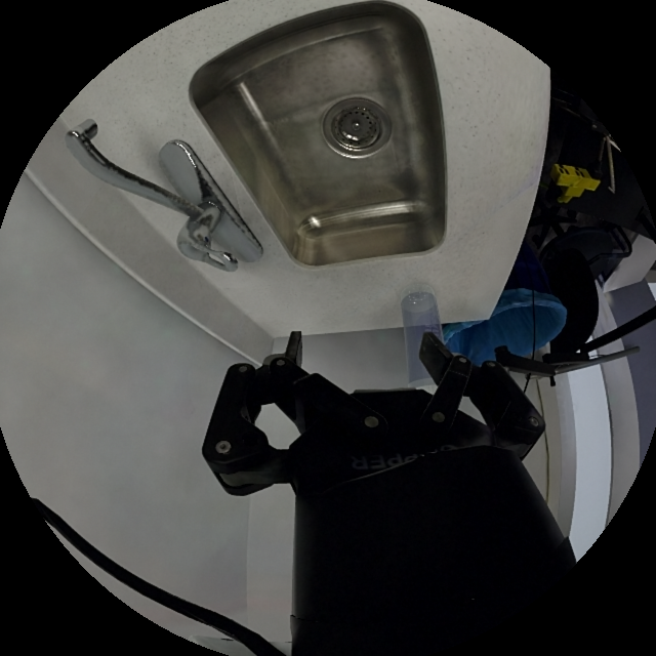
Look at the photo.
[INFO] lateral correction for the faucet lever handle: Left
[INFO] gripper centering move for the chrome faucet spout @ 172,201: Left: 8 inches; up: 5 inches
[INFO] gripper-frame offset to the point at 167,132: Left: 9 inches; up: 9 inches; forward: 5 inches
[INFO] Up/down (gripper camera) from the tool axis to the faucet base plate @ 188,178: Up
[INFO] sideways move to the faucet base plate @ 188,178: Left: 8 inches
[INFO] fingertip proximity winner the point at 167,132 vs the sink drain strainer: The point at 167,132
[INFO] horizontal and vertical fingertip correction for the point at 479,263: Right: 10 inches; up: 1 inch
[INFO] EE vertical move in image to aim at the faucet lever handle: Up
